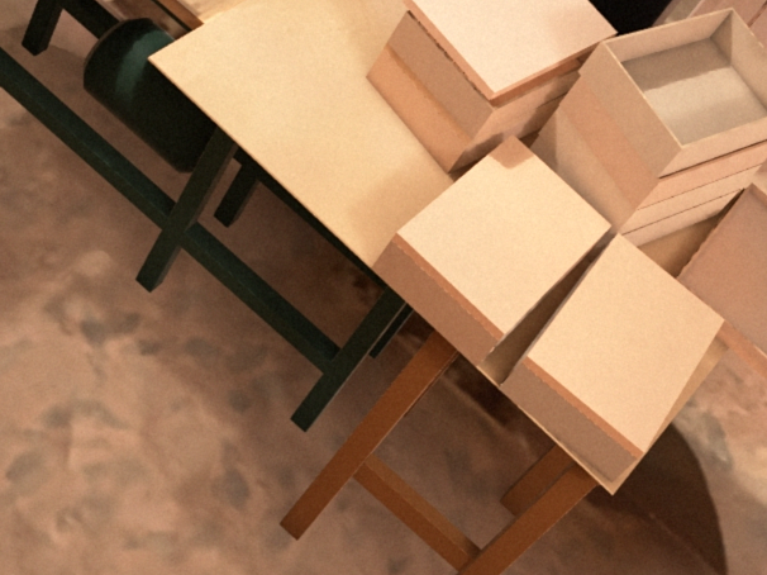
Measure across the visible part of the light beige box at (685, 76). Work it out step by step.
Physical size ≈ 26.0 cm
Edge pixels: (649, 27), (738, 149)
Apparent size = √((738 - 649)² + (149 - 27)²) = 151 px
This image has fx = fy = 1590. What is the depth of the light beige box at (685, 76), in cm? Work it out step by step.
Distance = focal length · physical size / apparent size = 1590 · 26.0 / 151 = 273.8 cm
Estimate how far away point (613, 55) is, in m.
2.655
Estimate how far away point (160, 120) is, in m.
3.175
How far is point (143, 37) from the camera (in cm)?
320.9
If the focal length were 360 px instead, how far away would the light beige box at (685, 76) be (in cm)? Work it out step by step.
Distance = focal length · physical size / apparent size = 360 · 26.0 / 151 = 62.0 cm
